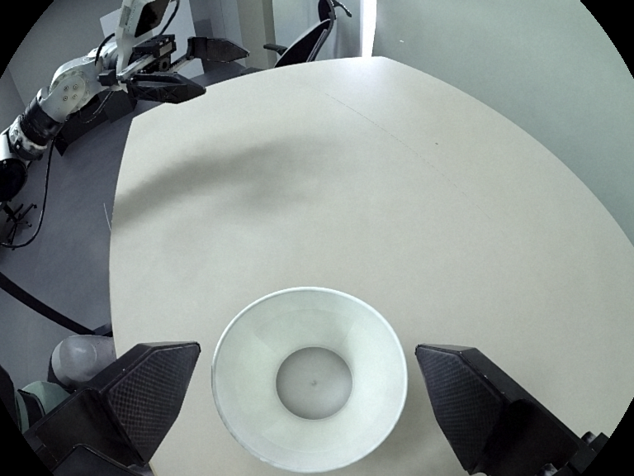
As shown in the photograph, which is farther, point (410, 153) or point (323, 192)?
point (410, 153)

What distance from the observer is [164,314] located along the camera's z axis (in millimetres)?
171

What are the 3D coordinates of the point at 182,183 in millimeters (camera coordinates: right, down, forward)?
(-167, -68, 265)

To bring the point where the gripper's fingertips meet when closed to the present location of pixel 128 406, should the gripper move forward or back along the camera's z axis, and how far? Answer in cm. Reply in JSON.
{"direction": "back", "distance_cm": 4.7}

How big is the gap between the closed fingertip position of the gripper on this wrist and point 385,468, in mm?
119

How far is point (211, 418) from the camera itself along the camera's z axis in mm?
126

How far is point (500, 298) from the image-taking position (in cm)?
17.2

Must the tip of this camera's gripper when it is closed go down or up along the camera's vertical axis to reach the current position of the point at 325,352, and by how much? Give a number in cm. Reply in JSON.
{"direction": "down", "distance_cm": 3.1}

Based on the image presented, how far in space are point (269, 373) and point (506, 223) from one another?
0.922ft

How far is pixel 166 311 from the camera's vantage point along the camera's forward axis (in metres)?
0.17

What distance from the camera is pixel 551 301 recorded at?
0.536 ft

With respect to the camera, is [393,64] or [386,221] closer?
[386,221]

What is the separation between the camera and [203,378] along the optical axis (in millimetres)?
143

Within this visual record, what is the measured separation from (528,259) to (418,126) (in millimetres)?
254

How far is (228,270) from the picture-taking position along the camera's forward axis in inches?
7.71

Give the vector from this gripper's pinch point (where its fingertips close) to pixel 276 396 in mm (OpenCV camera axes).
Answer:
(-20, 54, 48)

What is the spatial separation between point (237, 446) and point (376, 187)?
0.867ft

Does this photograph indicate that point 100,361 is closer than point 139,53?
No

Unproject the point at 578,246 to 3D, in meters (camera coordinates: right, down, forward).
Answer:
(0.364, 0.012, 0.199)

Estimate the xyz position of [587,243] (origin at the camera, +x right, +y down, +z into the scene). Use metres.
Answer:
(0.402, 0.008, 0.201)

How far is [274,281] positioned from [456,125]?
0.40 metres

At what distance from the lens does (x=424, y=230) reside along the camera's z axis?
217 mm

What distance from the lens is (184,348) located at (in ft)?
0.23

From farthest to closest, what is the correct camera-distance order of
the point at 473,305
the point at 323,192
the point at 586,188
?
the point at 586,188 → the point at 323,192 → the point at 473,305

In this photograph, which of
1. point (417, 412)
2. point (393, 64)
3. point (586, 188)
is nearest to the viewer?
point (417, 412)

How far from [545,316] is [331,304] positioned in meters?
0.23

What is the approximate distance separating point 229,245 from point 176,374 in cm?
15.7
